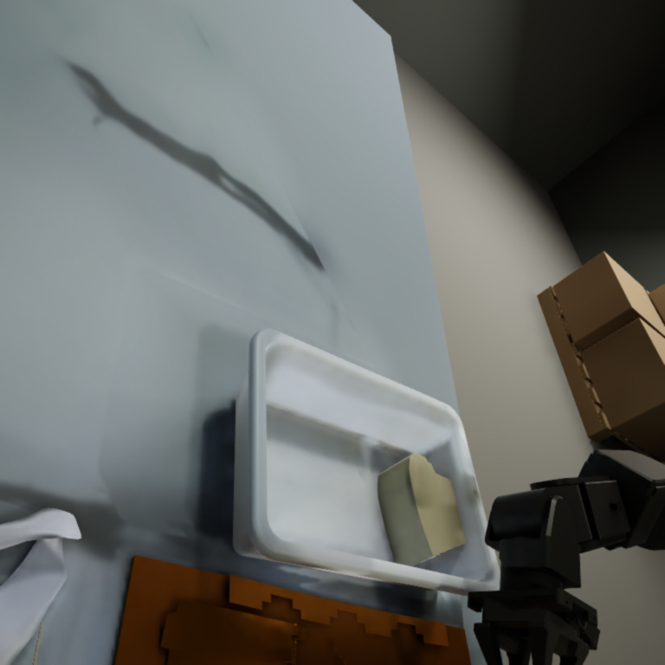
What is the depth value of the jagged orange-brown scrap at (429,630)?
64.1 centimetres
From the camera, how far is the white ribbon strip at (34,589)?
42.7 centimetres
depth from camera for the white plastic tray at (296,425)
70.0 centimetres
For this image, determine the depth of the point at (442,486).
72.3 centimetres
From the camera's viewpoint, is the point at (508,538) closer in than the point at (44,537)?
no
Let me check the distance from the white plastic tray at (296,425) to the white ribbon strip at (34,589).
33.3 centimetres
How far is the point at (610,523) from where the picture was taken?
66.9 centimetres
